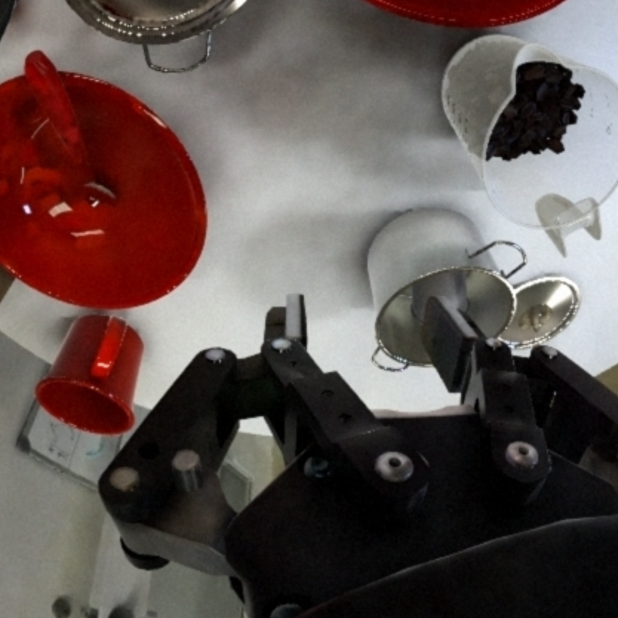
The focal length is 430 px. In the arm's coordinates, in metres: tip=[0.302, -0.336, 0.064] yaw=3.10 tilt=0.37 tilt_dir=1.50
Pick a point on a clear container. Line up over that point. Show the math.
Clear container: at (469, 101)
Where the gripper would land: (339, 164)
Gap right in the image ≈ 0.051 m
Gap up in the image ≈ 0.067 m
Image right, in the arm's axes = (cos(yaw), sin(yaw)) = (cos(3.10), sin(3.10)) = (-0.999, 0.042)
Image up, in the arm's axes = (-sin(yaw), cos(yaw)) = (-0.042, -0.999)
Move = gap right × image right + gap up × image up = 0.051 × (-0.999, 0.042) + 0.067 × (-0.042, -0.999) = (-0.054, -0.065) m
Target = tip + move = (0.302, -0.336) + (-0.054, -0.065) = (0.248, -0.401) m
Distance to move = √((-0.054)² + (-0.065)²) = 0.085 m
Lined up before moving (within 0.02 m)? 0.085 ≥ 0.02, so no
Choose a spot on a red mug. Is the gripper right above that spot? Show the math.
Red mug: at (95, 365)
Where the gripper would land: (339, 164)
Gap right in the image ≈ -0.174 m
Gap up in the image ≈ -0.128 m
Image right, in the arm's axes = (cos(yaw), sin(yaw)) = (cos(3.10), sin(3.10)) = (-0.999, 0.042)
Image up, in the arm's axes = (-sin(yaw), cos(yaw)) = (-0.042, -0.999)
Move = gap right × image right + gap up × image up = -0.174 × (-0.999, 0.042) + (-0.128) × (-0.042, -0.999) = (0.179, 0.121) m
Target = tip + move = (0.302, -0.336) + (0.179, 0.121) = (0.481, -0.215) m
Distance to move = √(0.179² + 0.121²) = 0.216 m
Lined up (within 0.02 m)? 0.216 ≥ 0.02, so no
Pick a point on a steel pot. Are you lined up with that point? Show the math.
Steel pot: at (400, 251)
Where the gripper would land: (339, 164)
Gap right in the image ≈ 0.041 m
Gap up in the image ≈ -0.040 m
Image right, in the arm's axes = (cos(yaw), sin(yaw)) = (cos(3.10), sin(3.10)) = (-0.999, 0.042)
Image up, in the arm's axes = (-sin(yaw), cos(yaw)) = (-0.042, -0.999)
Move = gap right × image right + gap up × image up = 0.041 × (-0.999, 0.042) + (-0.040) × (-0.042, -0.999) = (-0.039, 0.042) m
Target = tip + move = (0.302, -0.336) + (-0.039, 0.042) = (0.263, -0.294) m
Distance to move = √((-0.039)² + 0.042²) = 0.057 m
Lined up (within 0.02 m)? 0.057 ≥ 0.02, so no
